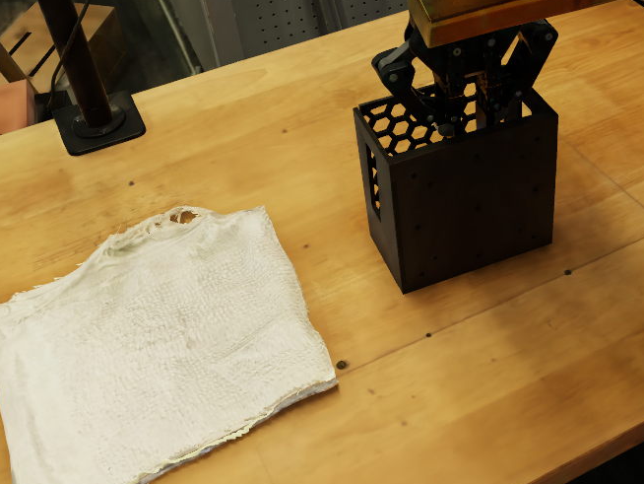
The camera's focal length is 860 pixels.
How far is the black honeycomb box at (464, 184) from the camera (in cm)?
67.7
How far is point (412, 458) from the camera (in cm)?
57.9
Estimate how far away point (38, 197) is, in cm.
80.1
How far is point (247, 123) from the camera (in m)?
0.87
